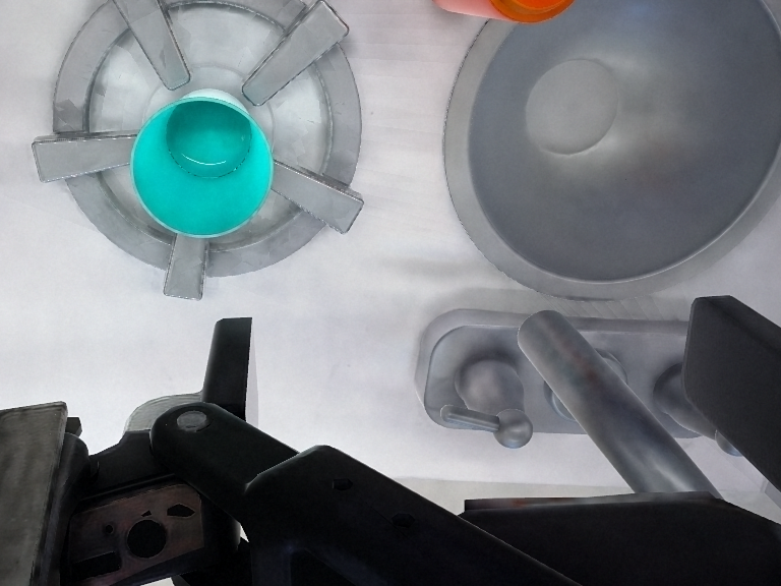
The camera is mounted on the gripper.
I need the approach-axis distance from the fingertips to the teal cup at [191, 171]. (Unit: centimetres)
Around 17.2 cm forward.
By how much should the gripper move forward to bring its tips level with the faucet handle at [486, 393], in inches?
6.1 in.
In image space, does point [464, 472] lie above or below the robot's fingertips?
In the image, point [464, 472] is below the robot's fingertips.
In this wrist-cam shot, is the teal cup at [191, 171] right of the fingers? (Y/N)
N
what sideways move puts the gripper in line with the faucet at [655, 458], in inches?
2.8 in to the right, approximately.
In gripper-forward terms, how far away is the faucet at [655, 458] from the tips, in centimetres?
4.1 cm.
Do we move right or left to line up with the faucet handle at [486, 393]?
My answer: right.
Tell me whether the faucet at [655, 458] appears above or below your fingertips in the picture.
The faucet at [655, 458] appears below the fingertips in the picture.
